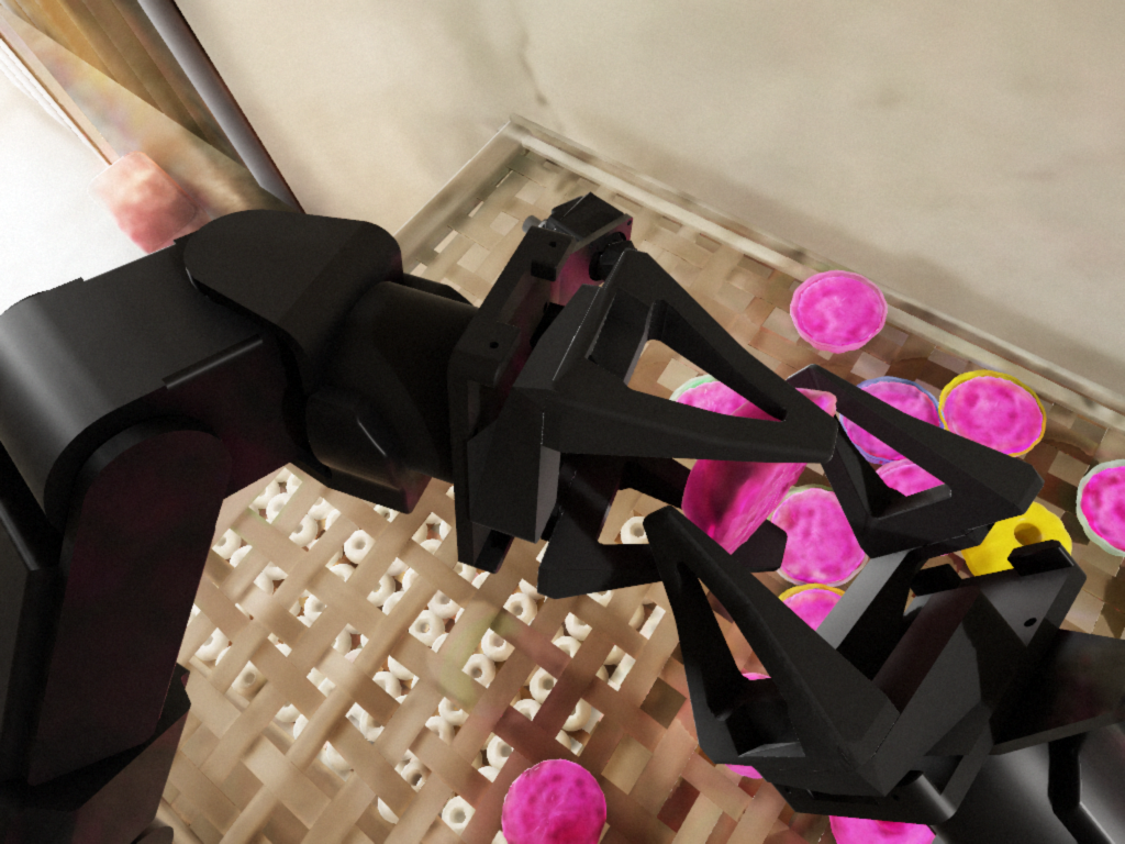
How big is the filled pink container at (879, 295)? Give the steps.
Actual span ~ 6.7 cm
Opposite edges: (797, 331), (879, 290)
Span in the image = sqrt((879 - 797)**2 + (331 - 290)**2) = 92 px
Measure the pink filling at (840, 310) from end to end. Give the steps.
Actual span ~ 5.7 cm
Opposite edges: (798, 302), (880, 319)
Span in the image = sqrt((880 - 798)**2 + (319 - 302)**2) = 84 px
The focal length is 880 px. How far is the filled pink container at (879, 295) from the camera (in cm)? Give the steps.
Distance from the camera = focal length * actual span / span in the image = 880 * 6.7 / 92 = 64.1 cm
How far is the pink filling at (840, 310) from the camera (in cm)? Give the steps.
Distance from the camera = focal length * actual span / span in the image = 880 * 5.7 / 84 = 59.7 cm
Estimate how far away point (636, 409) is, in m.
0.227
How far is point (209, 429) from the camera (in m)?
0.258
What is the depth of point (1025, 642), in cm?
25.3
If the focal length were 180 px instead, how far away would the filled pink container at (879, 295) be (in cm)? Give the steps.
Distance from the camera = focal length * actual span / span in the image = 180 * 6.7 / 92 = 13.1 cm
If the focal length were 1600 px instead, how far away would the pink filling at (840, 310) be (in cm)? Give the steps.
Distance from the camera = focal length * actual span / span in the image = 1600 * 5.7 / 84 = 108.6 cm
